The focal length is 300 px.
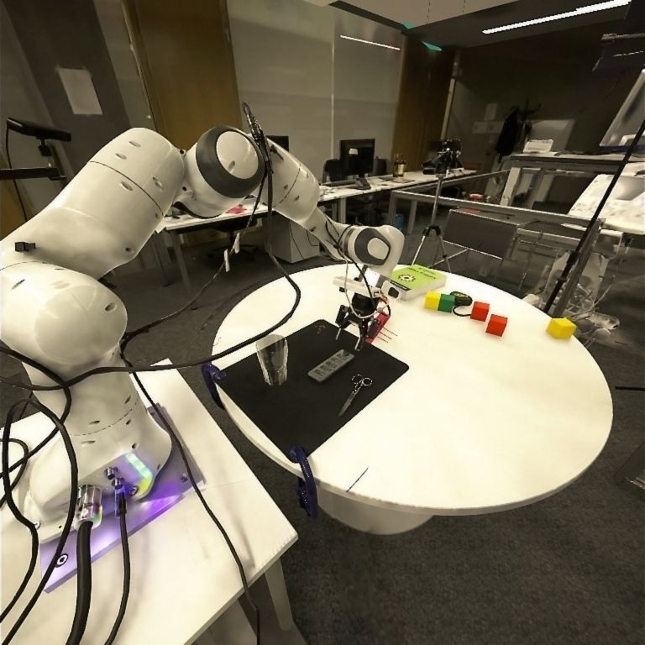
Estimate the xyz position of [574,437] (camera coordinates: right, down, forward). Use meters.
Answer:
(0.554, 0.253, 0.649)

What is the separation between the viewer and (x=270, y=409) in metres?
0.717

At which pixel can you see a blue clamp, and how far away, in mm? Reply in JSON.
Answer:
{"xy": [297, 453], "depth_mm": 583}

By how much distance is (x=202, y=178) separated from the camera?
46.0cm

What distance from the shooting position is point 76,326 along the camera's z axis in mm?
316

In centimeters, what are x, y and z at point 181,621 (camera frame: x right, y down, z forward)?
(-18.4, 39.2, 38.8)

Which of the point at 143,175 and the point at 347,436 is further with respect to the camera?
the point at 347,436

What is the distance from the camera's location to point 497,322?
3.138 feet

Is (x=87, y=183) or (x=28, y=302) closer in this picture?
(x=28, y=302)

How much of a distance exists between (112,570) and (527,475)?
726 mm

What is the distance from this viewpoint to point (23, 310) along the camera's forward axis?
0.301 meters

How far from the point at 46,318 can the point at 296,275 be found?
1.130 metres

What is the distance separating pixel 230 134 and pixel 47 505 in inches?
24.30

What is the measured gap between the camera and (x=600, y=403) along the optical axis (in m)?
0.732

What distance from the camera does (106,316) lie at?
0.340m

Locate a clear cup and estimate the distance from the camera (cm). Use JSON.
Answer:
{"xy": [276, 367], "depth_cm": 74.1}

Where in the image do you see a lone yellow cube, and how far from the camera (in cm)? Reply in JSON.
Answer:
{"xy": [561, 324], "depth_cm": 94.2}

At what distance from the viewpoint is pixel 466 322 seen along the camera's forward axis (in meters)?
1.050

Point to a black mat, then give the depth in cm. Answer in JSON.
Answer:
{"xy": [294, 414], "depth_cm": 70.4}

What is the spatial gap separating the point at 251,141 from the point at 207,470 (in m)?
0.586

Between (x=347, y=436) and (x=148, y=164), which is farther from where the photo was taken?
(x=347, y=436)
